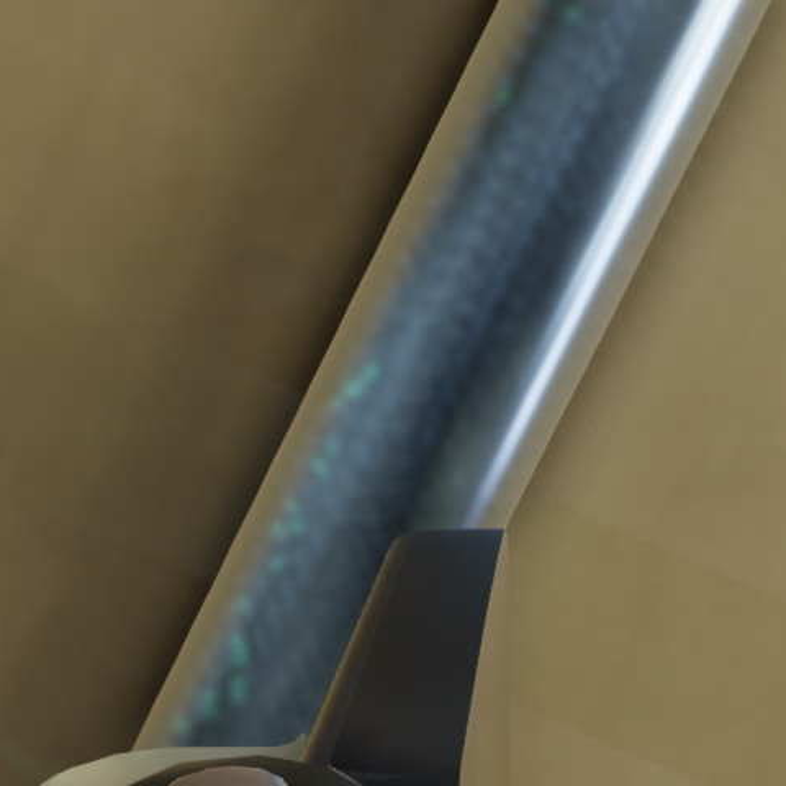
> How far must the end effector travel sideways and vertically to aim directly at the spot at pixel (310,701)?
You'd go 1.3in left and 0.5in down.
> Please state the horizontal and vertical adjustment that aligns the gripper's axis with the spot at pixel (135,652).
It's 2.2in left and 0.7in down.
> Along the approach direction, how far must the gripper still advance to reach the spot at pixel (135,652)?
1.9in along the approach axis.
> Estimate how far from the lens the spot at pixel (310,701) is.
Looks like 4.9in.
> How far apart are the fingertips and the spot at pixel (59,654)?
Around 3.2in to the spot at pixel (59,654).
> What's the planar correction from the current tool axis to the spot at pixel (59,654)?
Move the gripper 2.5in left and 0.7in down.
